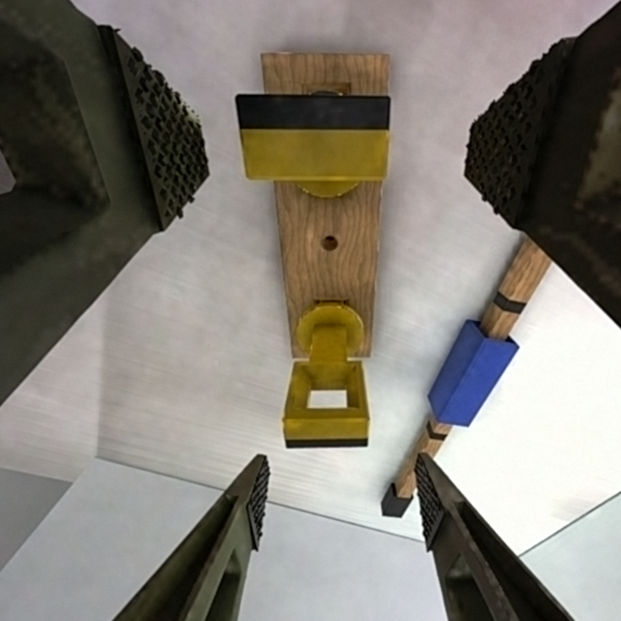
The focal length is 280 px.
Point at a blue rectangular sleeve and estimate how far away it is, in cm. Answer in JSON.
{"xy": [459, 384], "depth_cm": 23.1}
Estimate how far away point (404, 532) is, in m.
0.411
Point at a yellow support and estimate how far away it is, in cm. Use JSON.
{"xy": [307, 427], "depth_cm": 11.3}
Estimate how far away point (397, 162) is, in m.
0.183
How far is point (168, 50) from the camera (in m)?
0.154
